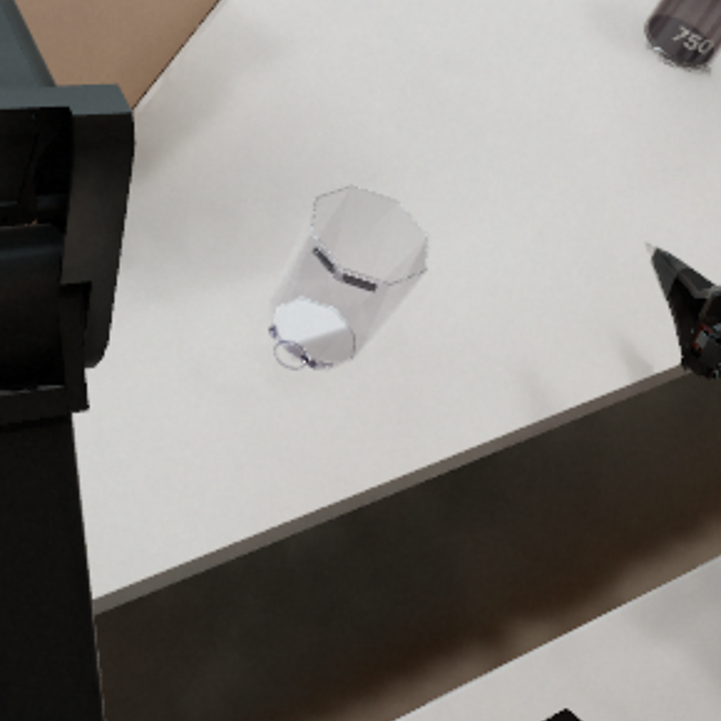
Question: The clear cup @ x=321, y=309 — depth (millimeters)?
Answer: 891 millimeters.

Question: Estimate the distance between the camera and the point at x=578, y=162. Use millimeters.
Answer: The depth is 1197 millimeters.

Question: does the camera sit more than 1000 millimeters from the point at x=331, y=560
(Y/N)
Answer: Y.

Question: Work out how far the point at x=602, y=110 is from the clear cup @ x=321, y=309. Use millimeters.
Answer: Straight line: 473 millimeters.

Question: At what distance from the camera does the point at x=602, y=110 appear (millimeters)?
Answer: Looks like 1259 millimeters.

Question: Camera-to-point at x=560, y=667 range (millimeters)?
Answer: It's 876 millimeters away.

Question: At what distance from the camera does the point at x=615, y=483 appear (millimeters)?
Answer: About 2066 millimeters from the camera.

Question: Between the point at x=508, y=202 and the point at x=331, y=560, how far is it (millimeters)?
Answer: Straight line: 777 millimeters.

